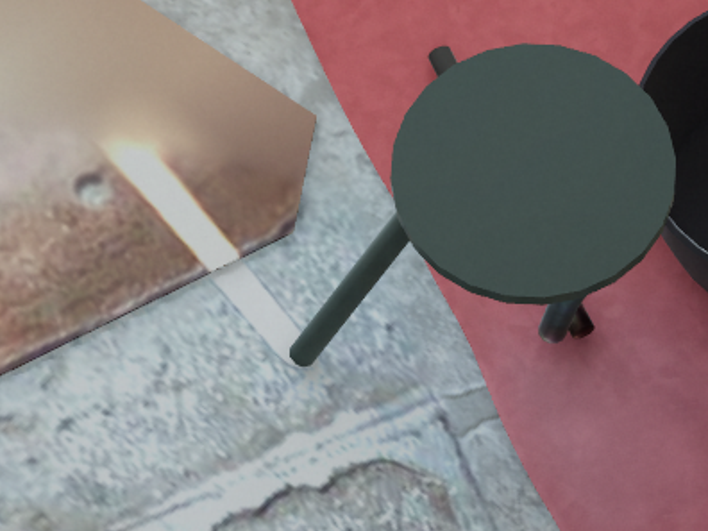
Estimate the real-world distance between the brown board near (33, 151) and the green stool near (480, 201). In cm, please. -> 60
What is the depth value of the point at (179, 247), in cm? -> 474
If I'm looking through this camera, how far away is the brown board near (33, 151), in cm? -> 480
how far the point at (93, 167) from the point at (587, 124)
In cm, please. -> 60
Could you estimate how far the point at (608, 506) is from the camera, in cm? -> 461
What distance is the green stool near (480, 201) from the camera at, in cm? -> 438
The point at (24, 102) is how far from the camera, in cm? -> 482
